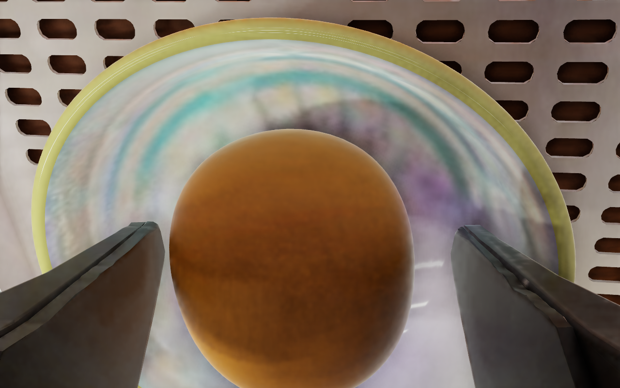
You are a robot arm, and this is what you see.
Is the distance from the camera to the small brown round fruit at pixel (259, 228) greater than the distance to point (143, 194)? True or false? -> false
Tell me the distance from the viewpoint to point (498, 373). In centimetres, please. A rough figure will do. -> 12
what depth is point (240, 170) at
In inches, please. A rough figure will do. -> 5
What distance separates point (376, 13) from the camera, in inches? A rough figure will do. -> 6
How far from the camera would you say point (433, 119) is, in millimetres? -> 143
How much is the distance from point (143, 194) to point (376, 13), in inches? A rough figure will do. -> 3
